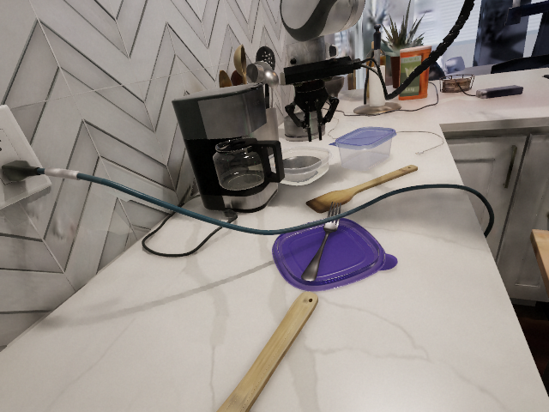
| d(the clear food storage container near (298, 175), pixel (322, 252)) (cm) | 27.5 |
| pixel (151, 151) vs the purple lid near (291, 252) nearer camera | purple lid near (291, 252) |
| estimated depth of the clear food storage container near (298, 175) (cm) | 71.1 |
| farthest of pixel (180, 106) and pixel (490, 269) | pixel (180, 106) |
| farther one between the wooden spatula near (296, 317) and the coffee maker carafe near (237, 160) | coffee maker carafe |
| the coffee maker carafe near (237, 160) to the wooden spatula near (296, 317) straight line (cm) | 35.3 |
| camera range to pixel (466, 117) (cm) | 101.7 |
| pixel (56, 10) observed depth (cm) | 45.6 |
